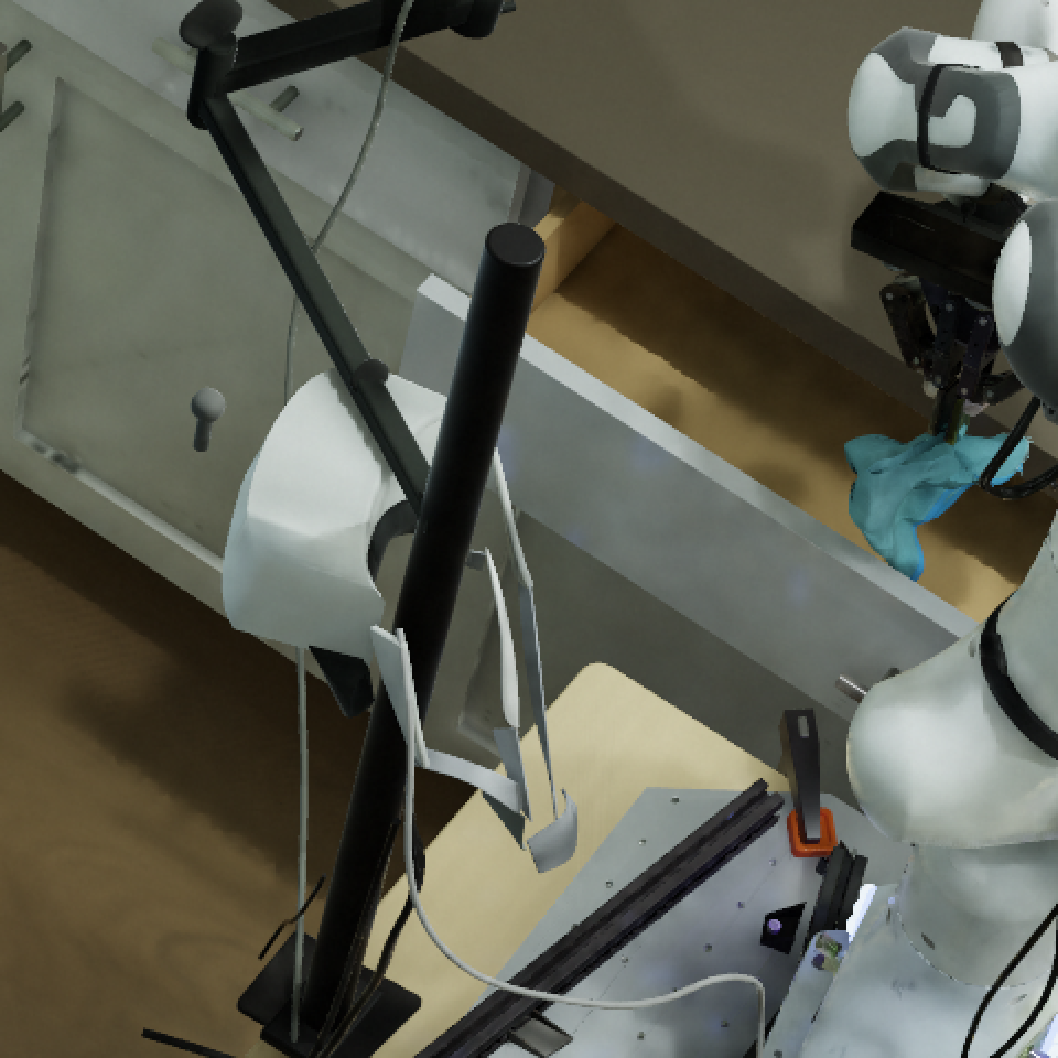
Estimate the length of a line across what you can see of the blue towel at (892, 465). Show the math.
Actual size ≈ 8.0 cm
Endpoints: (853, 441), (952, 502)
Size in pixels = √((952 − 853)² + (502 − 441)²) = 116 px
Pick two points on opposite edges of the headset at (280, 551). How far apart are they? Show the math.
Actual size ≈ 9.0 cm
Endpoints: (224, 549), (383, 557)
Size in pixels = √((383 − 224)² + (557 − 549)²) = 159 px
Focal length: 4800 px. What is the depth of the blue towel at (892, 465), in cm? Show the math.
Distance from the camera = focal length × actual size ÷ size in pixels = 4800 × 8.0 ÷ 116 = 331.0 cm
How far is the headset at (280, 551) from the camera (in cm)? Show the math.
Distance from the camera = focal length × actual size ÷ size in pixels = 4800 × 9.0 ÷ 159 = 271.7 cm
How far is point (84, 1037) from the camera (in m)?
3.910
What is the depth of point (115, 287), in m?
3.812
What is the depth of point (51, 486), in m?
4.036
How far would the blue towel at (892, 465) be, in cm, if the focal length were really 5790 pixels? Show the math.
Distance from the camera = focal length × actual size ÷ size in pixels = 5790 × 8.0 ÷ 116 = 399.3 cm
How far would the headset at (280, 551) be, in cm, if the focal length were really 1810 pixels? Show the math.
Distance from the camera = focal length × actual size ÷ size in pixels = 1810 × 9.0 ÷ 159 = 102.5 cm
